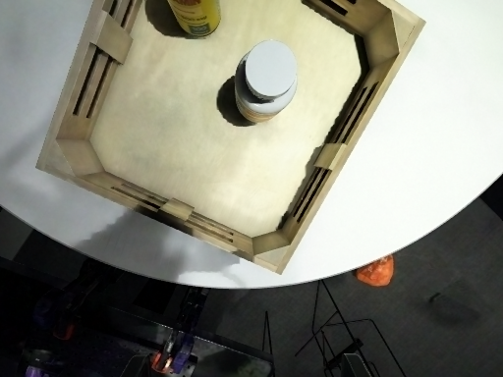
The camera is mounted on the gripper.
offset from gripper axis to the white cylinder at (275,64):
2.1cm to the right, 16.5cm up
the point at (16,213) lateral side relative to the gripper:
Left
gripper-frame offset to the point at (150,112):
12.0cm to the left, 14.8cm up, 17.6cm forward
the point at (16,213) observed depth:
27.8cm
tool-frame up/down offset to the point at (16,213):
2.2cm up
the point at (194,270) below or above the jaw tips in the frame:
Above
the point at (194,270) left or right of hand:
Left
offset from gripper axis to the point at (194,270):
8.0cm to the left, 6.6cm down
